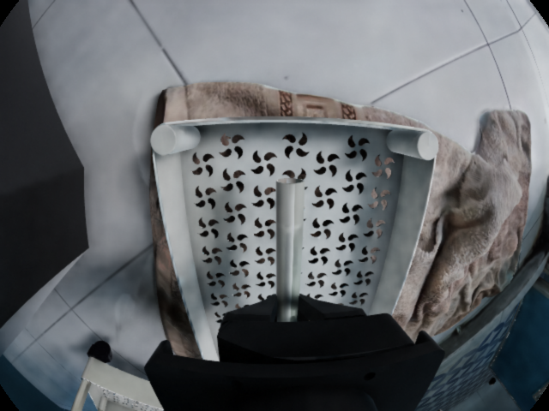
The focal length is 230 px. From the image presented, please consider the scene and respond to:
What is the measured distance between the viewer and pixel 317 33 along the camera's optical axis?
16.7cm

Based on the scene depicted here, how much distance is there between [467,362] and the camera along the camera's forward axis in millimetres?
400

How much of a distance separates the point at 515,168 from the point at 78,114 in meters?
0.601

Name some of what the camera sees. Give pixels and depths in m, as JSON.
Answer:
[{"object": "white perforated shelf", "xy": [168, 151], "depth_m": 0.123}]

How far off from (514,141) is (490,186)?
0.451 feet

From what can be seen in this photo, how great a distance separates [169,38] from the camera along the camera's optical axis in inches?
6.28

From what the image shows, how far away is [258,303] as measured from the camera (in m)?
0.110

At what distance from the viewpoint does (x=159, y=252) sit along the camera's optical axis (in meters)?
0.216

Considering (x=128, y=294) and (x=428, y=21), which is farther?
(x=128, y=294)

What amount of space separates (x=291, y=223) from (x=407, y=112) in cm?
18.3

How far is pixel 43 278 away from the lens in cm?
11.1

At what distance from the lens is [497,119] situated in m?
0.179

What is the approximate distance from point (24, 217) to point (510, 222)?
2.017 ft

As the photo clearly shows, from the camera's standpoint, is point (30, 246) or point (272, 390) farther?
point (30, 246)

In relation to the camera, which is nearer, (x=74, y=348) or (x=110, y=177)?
(x=110, y=177)

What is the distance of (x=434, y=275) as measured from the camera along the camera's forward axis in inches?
8.24

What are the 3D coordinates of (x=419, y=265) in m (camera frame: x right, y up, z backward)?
(0.155, -0.065, -0.202)

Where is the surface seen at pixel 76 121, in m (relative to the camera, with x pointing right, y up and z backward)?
(-0.224, 0.096, -0.173)
